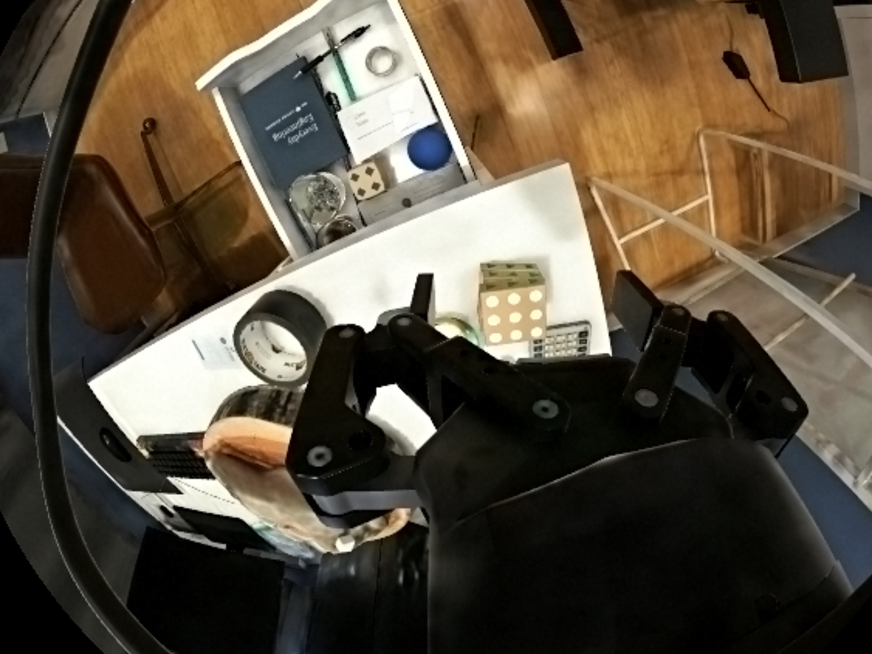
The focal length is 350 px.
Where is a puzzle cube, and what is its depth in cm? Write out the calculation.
Location: (507, 323)
Edges: (511, 263), (511, 344)
Size in the image = 344 − 263 = 81 px
Real size ≈ 7.5 cm
Depth = focal length × real size ÷ size in the image = 350 × 7.5 ÷ 81 = 32.4 cm
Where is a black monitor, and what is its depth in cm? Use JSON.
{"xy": [202, 581], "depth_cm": 47.4}
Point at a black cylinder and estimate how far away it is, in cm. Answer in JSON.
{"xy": [291, 310], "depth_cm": 32.4}
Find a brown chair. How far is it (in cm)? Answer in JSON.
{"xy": [93, 259], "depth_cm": 59.8}
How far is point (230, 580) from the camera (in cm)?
49.3
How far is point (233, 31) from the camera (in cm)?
76.6
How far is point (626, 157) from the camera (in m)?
1.005
